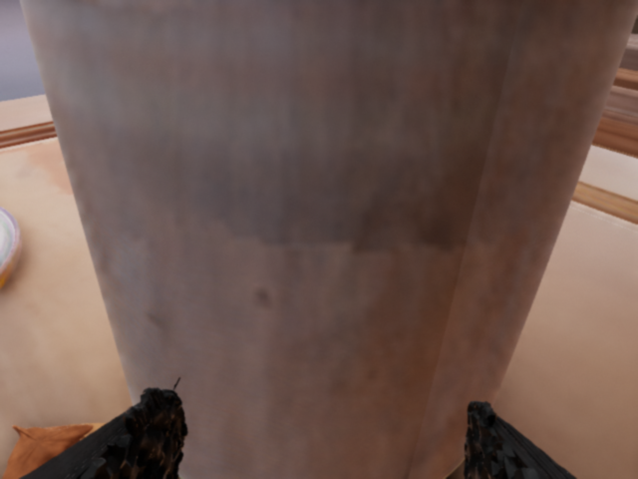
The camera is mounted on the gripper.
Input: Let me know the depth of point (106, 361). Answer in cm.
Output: Depth: 22.8 centimeters.
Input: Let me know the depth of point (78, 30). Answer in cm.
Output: Depth: 9.4 centimeters.
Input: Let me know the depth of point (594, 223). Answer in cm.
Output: Depth: 35.4 centimeters.
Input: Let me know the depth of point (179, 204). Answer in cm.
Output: Depth: 10.4 centimeters.
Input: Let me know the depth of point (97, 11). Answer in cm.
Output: Depth: 8.9 centimeters.
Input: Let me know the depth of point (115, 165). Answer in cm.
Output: Depth: 10.8 centimeters.
